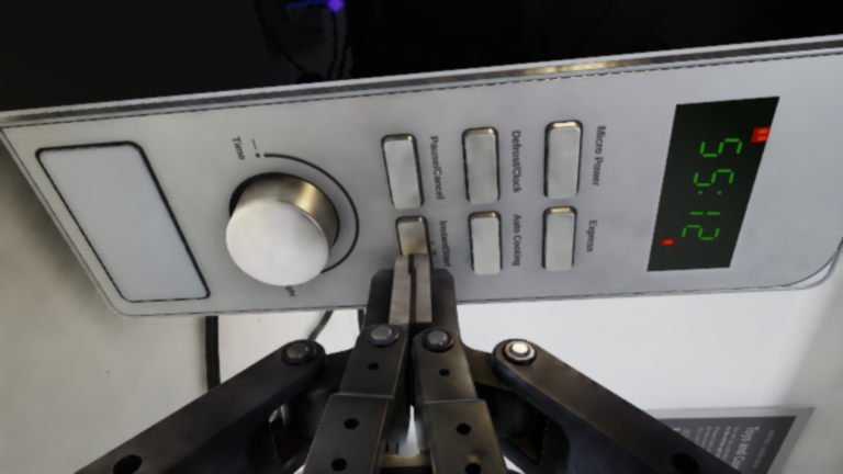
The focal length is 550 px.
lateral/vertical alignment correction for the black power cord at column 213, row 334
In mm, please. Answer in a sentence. Pointing the fingers straight at the black power cord at column 213, row 334 calls for a shift of 106 mm left and 86 mm down.
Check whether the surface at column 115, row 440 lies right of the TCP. No
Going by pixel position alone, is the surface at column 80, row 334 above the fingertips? No.
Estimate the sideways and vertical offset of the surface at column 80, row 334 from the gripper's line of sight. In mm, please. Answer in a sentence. In the wrist camera view, aligning the jaws with the surface at column 80, row 334 takes a move of 122 mm left and 33 mm down.
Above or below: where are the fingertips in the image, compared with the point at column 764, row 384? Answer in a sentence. In the image, the fingertips are above the point at column 764, row 384.
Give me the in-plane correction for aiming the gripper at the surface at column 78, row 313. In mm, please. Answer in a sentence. The sideways and vertical offset from the gripper's axis to the surface at column 78, row 313 is 123 mm left and 26 mm down.
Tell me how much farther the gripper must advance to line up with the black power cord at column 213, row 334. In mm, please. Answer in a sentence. In the pointing direction, the distance still to close between the jaws and the black power cord at column 213, row 334 is 83 mm.
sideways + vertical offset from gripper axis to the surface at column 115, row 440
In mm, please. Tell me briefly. It's 118 mm left and 79 mm down.
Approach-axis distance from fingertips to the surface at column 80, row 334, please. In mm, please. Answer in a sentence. For the fingertips to be even with the surface at column 80, row 334, the arm must advance 15 mm.
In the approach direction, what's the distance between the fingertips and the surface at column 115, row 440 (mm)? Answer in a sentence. Ignoring sideways offset, the surface at column 115, row 440 is ahead of the fingertips along the gripper's axis by 7 mm.
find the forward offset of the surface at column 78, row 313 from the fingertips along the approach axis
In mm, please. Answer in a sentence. Measured along the approach axis, the fingertips are short of the surface at column 78, row 313 by 18 mm.
